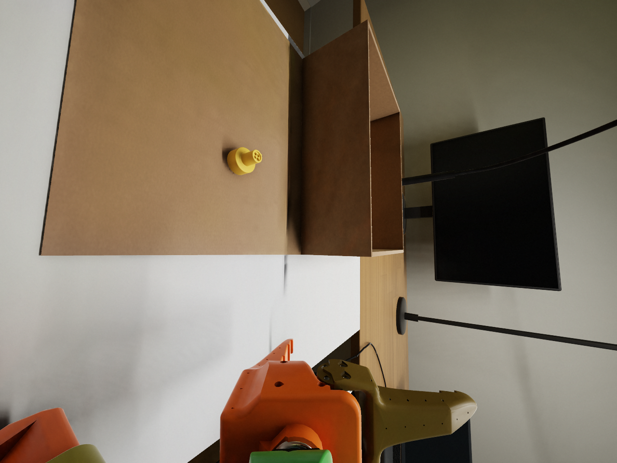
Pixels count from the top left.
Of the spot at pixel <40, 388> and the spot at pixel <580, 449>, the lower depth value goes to the spot at pixel <40, 388>.
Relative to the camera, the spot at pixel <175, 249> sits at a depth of 164 millimeters.
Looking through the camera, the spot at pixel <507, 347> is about 870 millimeters away.
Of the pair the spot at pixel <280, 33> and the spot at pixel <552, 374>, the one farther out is the spot at pixel <552, 374>.
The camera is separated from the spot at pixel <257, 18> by 246 millimeters.
